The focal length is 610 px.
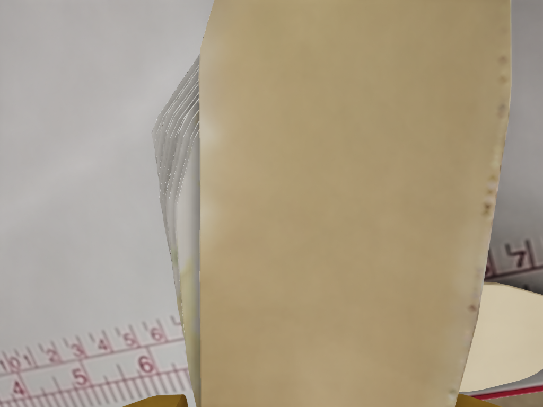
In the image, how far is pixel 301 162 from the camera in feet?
0.216

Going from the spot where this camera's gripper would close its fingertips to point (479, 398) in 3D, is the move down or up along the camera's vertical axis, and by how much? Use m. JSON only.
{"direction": "down", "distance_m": 0.024}

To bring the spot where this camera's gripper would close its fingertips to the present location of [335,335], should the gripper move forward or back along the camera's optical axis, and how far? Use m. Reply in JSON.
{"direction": "back", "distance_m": 0.024}

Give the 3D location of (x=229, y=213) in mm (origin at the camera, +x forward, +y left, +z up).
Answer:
(70, 5, -1)

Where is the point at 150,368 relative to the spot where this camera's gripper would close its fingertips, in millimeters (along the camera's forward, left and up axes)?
(102, 44, -21)

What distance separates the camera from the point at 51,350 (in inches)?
7.98

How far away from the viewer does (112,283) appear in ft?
0.622

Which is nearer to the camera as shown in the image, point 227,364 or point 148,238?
point 227,364

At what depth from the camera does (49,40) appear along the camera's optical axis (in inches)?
6.65

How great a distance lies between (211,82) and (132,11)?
107mm

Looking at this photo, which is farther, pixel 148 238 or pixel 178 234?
pixel 148 238

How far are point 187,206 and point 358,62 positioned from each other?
30 millimetres

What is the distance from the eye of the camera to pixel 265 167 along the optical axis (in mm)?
67

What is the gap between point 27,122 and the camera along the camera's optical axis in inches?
7.02

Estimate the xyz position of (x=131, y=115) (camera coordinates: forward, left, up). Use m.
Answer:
(0.171, 0.039, 0.025)

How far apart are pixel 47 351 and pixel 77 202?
2.21 inches

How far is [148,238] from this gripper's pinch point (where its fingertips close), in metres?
0.099

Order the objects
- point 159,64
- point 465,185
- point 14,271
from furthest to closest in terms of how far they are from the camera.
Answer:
1. point 14,271
2. point 159,64
3. point 465,185

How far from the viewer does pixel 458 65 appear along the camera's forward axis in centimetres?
5.8

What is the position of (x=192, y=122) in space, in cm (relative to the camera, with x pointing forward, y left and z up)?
(7.7, 1.0, 1.0)

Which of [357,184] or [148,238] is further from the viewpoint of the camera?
[148,238]

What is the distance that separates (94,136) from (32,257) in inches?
1.86

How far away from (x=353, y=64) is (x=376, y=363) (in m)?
0.034

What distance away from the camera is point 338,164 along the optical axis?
64 mm

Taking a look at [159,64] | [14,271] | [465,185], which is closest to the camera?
[465,185]

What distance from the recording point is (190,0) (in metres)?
0.158
